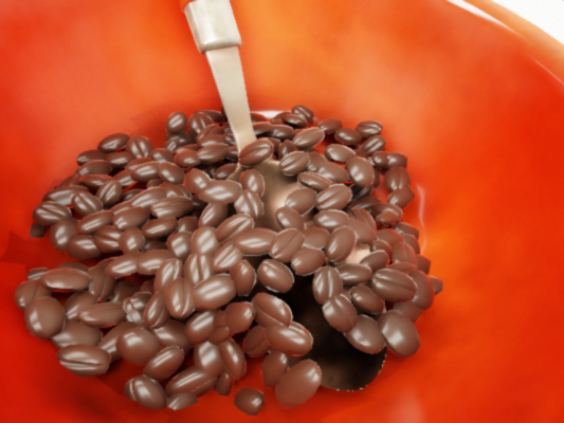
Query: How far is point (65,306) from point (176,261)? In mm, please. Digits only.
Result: 27
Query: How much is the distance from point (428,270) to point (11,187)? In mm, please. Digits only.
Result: 112
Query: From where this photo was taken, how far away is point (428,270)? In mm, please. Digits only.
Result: 112
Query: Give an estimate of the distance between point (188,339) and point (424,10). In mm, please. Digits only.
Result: 114
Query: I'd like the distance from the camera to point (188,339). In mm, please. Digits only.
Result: 92
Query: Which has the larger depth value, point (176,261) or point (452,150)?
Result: point (452,150)
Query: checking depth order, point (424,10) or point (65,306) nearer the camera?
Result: point (65,306)
